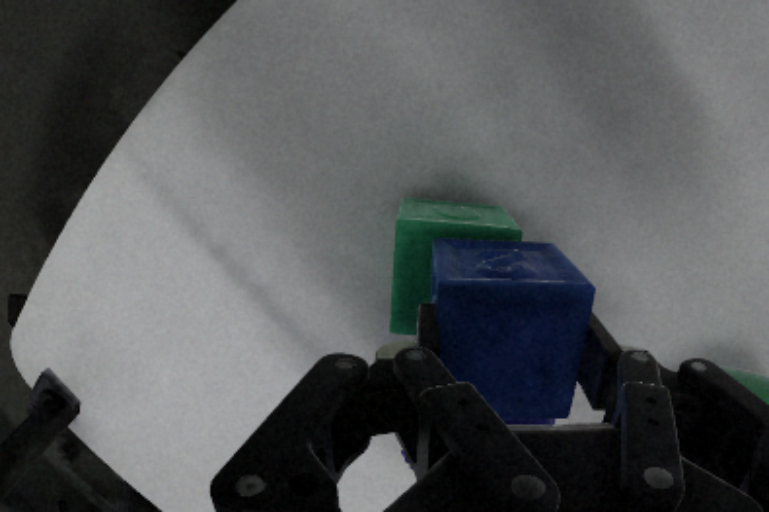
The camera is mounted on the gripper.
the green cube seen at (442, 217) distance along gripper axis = 0.047 metres
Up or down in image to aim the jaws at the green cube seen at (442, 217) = up
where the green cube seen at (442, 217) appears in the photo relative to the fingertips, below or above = above
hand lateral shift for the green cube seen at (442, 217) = left: 0.022 metres
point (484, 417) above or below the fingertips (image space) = below
